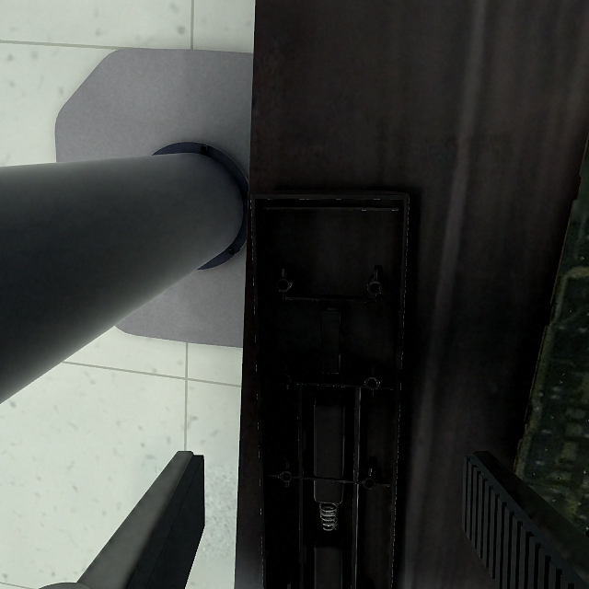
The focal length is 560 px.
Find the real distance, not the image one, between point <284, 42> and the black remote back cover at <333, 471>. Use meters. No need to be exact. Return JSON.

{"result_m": 0.13}

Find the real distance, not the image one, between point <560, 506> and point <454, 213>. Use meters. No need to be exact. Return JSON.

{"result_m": 0.10}

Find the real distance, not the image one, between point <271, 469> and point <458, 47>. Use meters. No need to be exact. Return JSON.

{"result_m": 0.14}

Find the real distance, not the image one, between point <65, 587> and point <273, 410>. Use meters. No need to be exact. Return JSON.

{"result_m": 0.10}

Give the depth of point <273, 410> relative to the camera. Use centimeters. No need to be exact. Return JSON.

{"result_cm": 18}

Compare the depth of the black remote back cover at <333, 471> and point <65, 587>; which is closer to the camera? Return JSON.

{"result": "point <65, 587>"}

